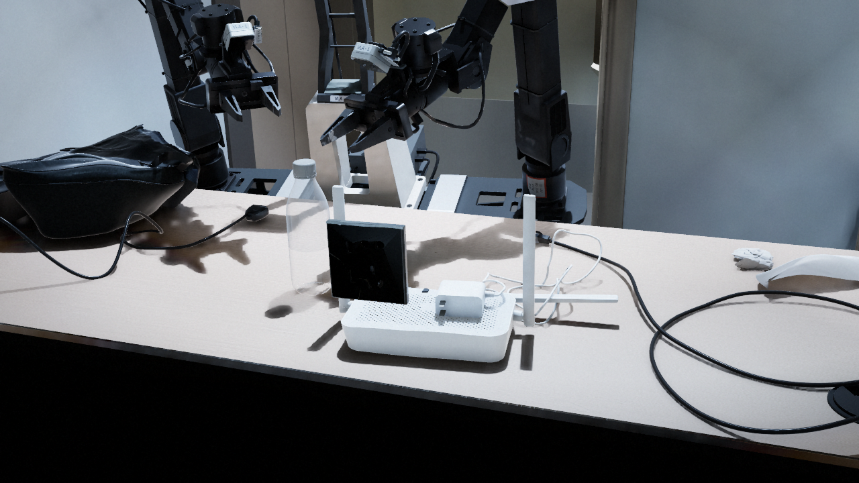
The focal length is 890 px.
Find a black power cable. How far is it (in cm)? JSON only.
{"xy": [251, 212], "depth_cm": 146.5}
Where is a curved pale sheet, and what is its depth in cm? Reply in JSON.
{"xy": [845, 272], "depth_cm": 118.7}
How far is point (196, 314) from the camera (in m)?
1.155
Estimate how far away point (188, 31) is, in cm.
143.1
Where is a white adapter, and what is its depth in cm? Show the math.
Position in the image: (454, 304)
Edges: (435, 297), (485, 300)
Span in the image = √((485 − 435)² + (300 − 297)²) = 50 px
Physical span ≈ 6.0 cm
Depth = focal length × physical span ÷ span in the image = 890 × 6.0 ÷ 50 = 106.8 cm
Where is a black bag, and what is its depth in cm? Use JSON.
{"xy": [47, 188], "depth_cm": 136.1}
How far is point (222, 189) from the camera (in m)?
1.747
